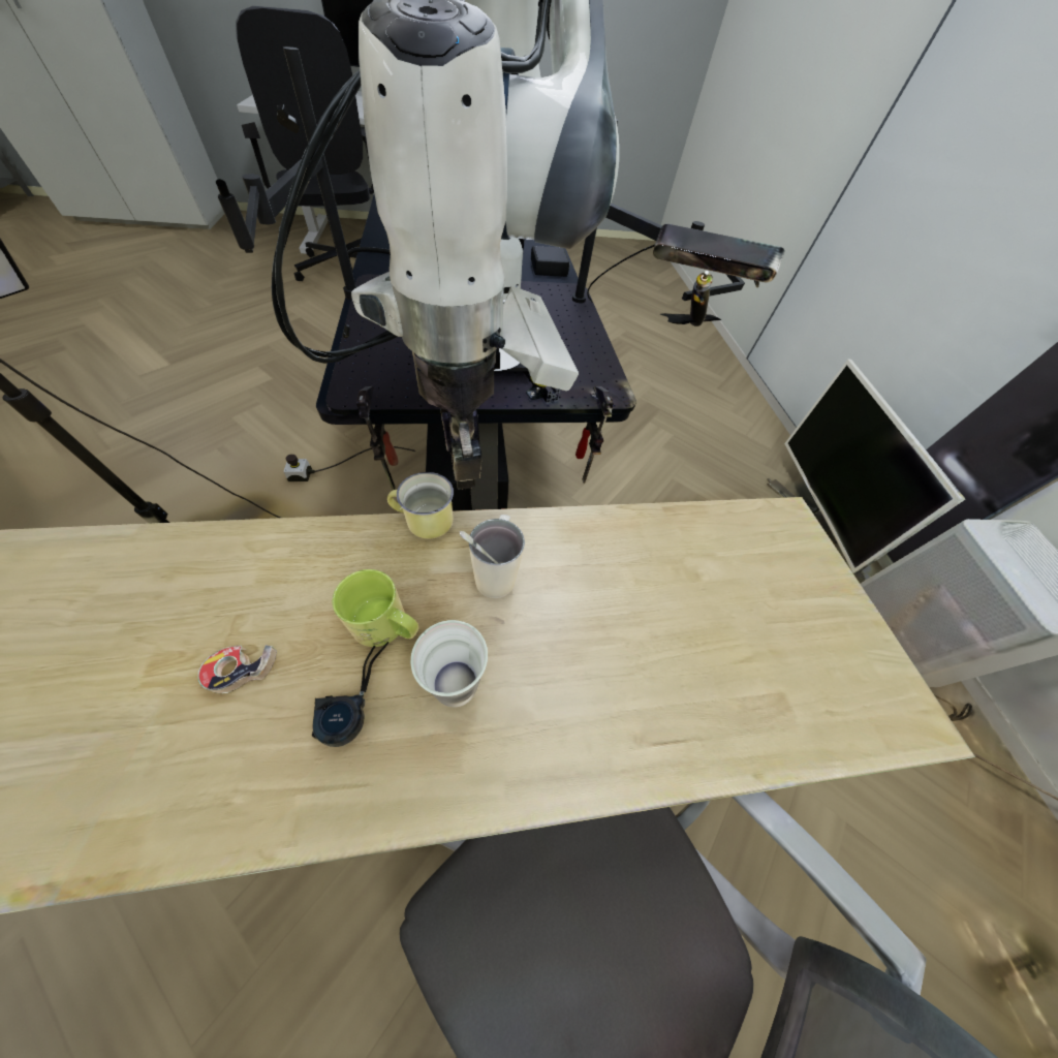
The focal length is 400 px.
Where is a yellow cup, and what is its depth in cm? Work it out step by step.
Pixel: (419, 497)
Edge pixels: (407, 477), (449, 530)
Size in pixels = √((449 - 407)² + (530 - 477)²) = 68 px
Physical size ≈ 12.0 cm
Distance from the camera = focal length × physical size / size in pixels = 400 × 12.0 / 68 = 70.6 cm
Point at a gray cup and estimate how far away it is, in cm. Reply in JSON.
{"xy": [443, 674], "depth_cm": 59.3}
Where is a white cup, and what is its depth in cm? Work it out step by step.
Pixel: (488, 572)
Edge pixels: (471, 561), (522, 552)
Size in pixels = √((522 - 471)² + (561 - 552)²) = 52 px
Physical size ≈ 7.8 cm
Distance from the camera = focal length × physical size / size in pixels = 400 × 7.8 / 52 = 60.0 cm
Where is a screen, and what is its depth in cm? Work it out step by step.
Pixel: (846, 476)
Edge pixels: (812, 495), (908, 428)
Size in pixels = √((908 - 812)² + (495 - 428)²) = 117 px
Physical size ≈ 44.0 cm
Distance from the camera = focal length × physical size / size in pixels = 400 × 44.0 / 117 = 150.4 cm
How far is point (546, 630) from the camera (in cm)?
65.5
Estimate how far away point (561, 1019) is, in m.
0.559
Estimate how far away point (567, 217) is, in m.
0.312
